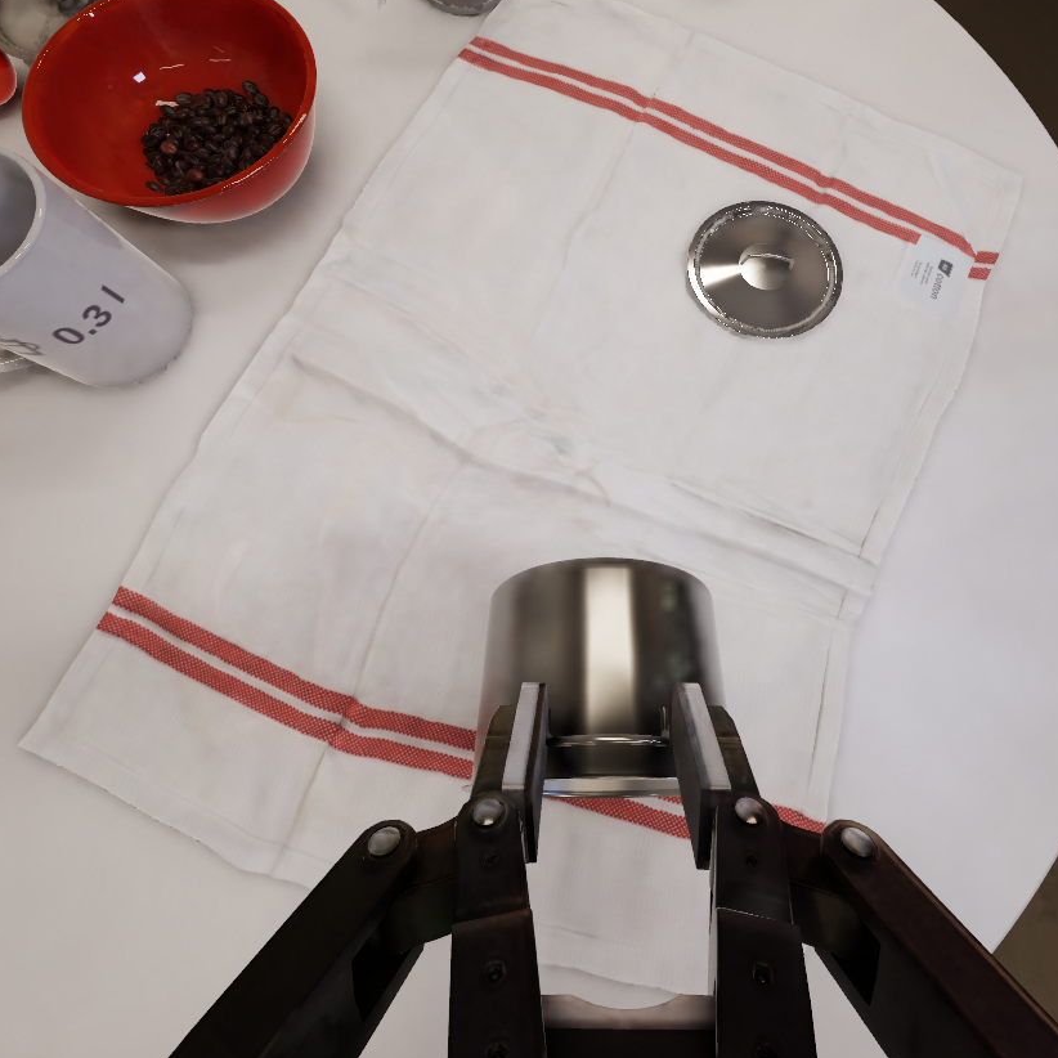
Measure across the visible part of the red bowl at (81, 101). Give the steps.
Actual size ≈ 16.2 cm
Edges: (21, 94), (315, 103)
Size in the image = √((315 − 21)² + (103 − 94)²) = 294 px
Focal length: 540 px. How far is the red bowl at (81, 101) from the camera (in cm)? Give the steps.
Depth = focal length × actual size / size in the image = 540 × 16.2 / 294 = 29.8 cm
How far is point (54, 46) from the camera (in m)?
0.313
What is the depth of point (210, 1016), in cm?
7.5
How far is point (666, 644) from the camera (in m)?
0.173
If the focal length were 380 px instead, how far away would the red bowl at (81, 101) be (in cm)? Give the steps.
Depth = focal length × actual size / size in the image = 380 × 16.2 / 294 = 20.9 cm
